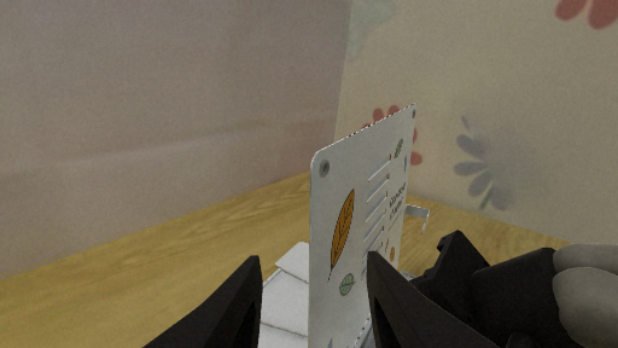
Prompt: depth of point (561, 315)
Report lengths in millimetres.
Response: That's 160 mm.

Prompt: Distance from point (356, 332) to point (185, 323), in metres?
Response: I'd say 0.214 m.

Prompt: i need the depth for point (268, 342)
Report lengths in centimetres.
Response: Looks like 27.3 cm.

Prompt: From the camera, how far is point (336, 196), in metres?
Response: Looks like 0.165 m.

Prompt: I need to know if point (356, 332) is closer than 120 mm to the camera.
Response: no

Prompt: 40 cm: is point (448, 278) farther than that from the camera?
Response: no

